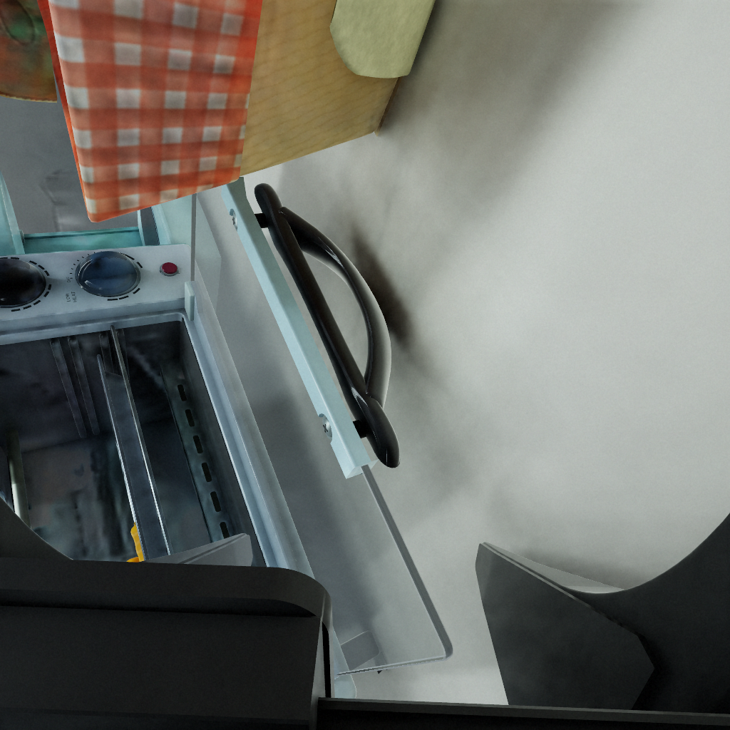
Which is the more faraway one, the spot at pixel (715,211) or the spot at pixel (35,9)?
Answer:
spot at pixel (35,9)
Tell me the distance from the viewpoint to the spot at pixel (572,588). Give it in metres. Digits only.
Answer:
0.092
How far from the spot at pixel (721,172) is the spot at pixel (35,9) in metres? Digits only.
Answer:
0.218
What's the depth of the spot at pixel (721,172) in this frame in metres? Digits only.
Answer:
0.090
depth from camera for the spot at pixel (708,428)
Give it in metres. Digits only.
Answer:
0.101
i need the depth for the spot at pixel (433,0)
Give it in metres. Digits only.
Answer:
0.140
